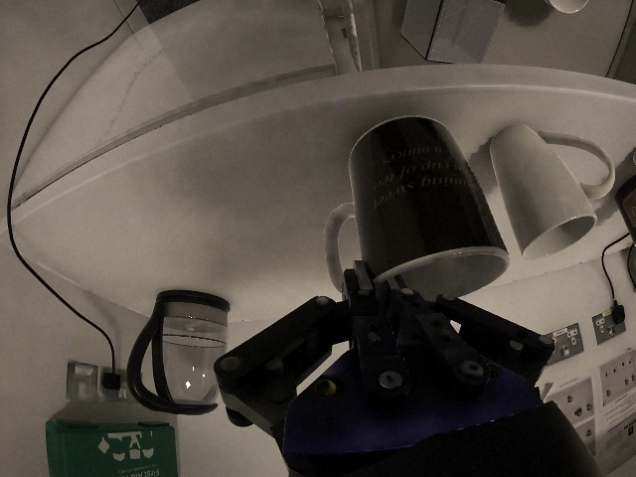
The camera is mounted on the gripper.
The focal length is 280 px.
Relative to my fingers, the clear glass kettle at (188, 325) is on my left.
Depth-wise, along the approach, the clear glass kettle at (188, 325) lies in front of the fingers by 23.8 centimetres.
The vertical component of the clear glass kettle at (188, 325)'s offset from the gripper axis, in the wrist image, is 22.5 centimetres down.
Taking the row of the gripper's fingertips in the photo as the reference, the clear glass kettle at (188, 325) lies below it.
